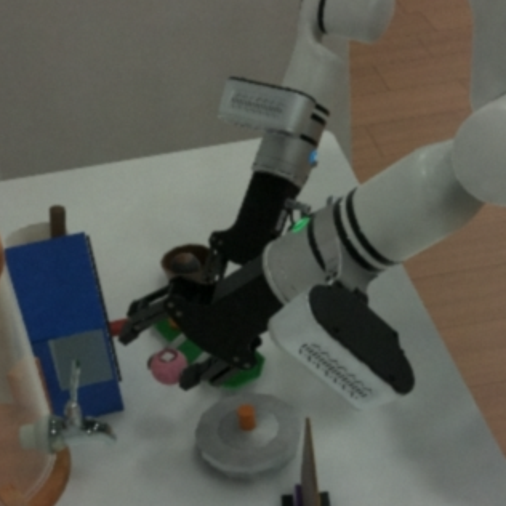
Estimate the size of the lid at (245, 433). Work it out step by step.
Physical span ≈ 10.3 cm
Edge pixels: (195, 433), (300, 433)
Apparent span = 300 − 195 = 105 px
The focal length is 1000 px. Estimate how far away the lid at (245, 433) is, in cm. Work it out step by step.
Distance = focal length × physical span / apparent span = 1000 × 10.3 / 105 = 98.1 cm
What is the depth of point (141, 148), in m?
2.257
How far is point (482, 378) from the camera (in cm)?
211.2
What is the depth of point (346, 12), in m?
1.005
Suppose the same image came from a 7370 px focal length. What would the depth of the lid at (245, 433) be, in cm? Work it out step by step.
Distance = focal length × physical span / apparent span = 7370 × 10.3 / 105 = 723.0 cm
